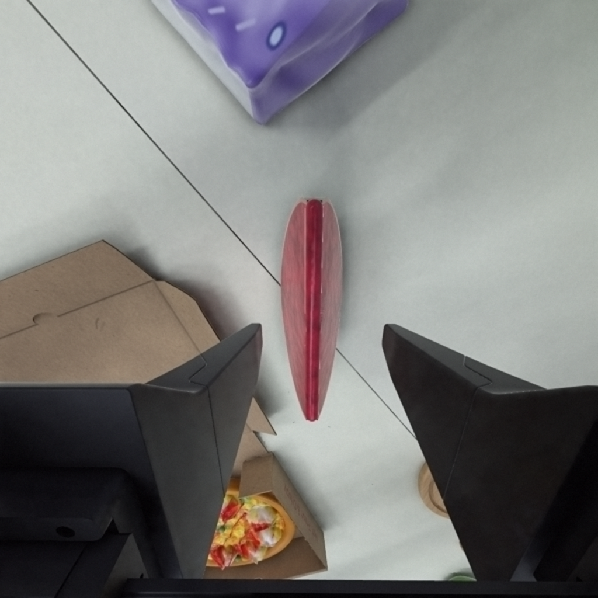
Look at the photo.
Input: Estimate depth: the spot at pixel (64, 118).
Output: Approx. 15.5 centimeters
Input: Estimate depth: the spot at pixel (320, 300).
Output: Approx. 15.0 centimeters
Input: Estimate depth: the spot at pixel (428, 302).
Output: Approx. 22.2 centimeters
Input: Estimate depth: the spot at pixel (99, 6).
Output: Approx. 13.6 centimeters
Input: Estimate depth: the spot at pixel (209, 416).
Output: Approx. 6.2 centimeters
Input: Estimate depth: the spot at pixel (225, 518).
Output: Approx. 28.4 centimeters
